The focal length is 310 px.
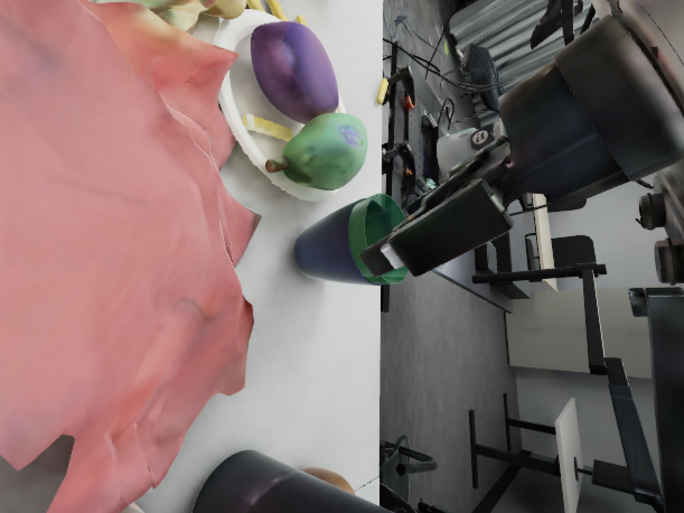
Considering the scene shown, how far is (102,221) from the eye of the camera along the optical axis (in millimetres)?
117

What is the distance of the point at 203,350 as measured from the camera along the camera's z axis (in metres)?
0.171

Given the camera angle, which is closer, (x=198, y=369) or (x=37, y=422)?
(x=37, y=422)

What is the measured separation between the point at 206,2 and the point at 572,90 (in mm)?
213

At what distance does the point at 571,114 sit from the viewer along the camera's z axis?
0.138m

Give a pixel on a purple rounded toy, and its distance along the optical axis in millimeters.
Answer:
[288,74], 259 millimeters

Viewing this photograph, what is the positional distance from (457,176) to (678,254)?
106 mm

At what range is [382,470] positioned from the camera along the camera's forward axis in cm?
105.5

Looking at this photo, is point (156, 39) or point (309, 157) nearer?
point (156, 39)

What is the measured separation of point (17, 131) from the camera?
0.329 feet

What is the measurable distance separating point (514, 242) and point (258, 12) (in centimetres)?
134.2

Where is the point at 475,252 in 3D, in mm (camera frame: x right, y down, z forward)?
(506, -16, 1161)

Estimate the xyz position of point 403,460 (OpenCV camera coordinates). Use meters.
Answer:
(0.237, 0.782, 1.168)

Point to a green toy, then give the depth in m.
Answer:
(325, 156), 0.264 m

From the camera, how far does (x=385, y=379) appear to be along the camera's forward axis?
193.2 cm

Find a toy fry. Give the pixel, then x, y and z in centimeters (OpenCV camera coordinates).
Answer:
[255, 122], at (-7.7, -12.0, 27.4)

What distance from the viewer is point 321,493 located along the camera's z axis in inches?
6.90

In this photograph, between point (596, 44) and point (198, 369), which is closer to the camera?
point (596, 44)

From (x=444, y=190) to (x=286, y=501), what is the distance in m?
0.203

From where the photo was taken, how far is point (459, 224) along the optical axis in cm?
15.0
